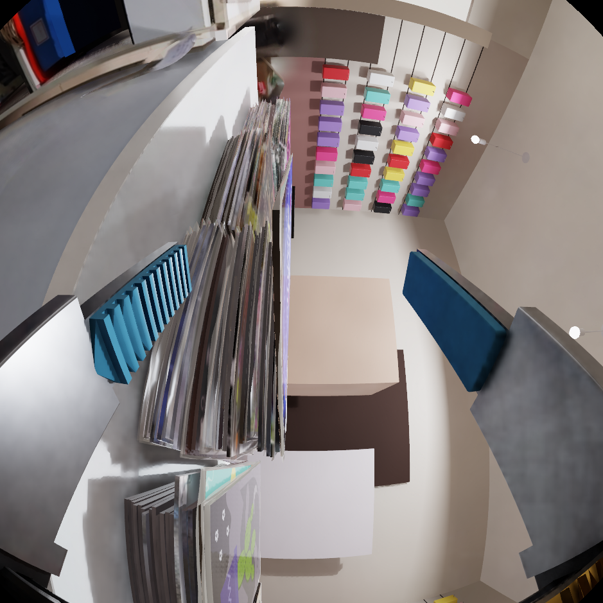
Measured from the camera, the blue jellyfish plaque at pixel 280,334 is 5.2 inches away.
Measured from the camera, the spot at pixel 248,548 is 9.1 inches away.
Measured from the camera, the spot at pixel 533,380 is 1.4 inches away.
